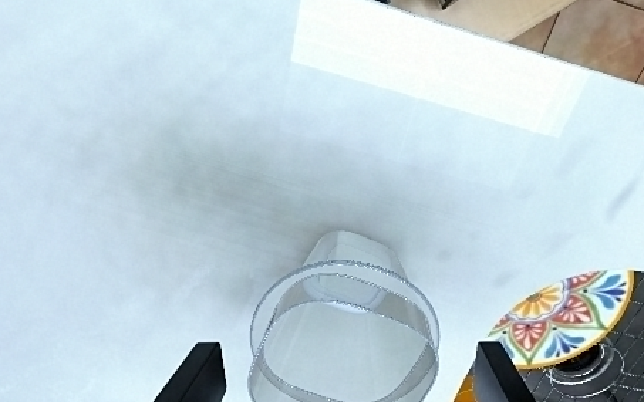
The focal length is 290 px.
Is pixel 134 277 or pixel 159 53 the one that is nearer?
pixel 159 53

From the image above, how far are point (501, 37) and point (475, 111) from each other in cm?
23.4

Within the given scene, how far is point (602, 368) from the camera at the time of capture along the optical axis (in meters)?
0.45

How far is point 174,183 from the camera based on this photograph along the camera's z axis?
0.16 m

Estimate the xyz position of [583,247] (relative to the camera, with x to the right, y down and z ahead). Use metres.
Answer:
(0.145, 0.025, 0.138)

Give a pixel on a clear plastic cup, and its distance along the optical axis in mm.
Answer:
(340,335), 156 mm

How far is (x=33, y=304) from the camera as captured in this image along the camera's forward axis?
0.668 ft

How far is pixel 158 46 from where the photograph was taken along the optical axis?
0.14 meters

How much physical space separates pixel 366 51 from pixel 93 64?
0.399ft

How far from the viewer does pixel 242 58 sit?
0.438 feet

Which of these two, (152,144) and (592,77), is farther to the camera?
(152,144)

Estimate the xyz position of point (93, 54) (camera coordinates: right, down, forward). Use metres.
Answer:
(-0.097, -0.066, 0.144)

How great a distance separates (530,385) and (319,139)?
0.62 metres

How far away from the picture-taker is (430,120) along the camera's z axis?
0.13m

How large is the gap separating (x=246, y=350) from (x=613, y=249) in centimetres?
22.3

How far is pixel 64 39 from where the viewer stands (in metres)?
0.14

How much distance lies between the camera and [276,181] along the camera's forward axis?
15.2 centimetres

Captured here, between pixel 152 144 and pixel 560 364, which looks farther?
pixel 560 364
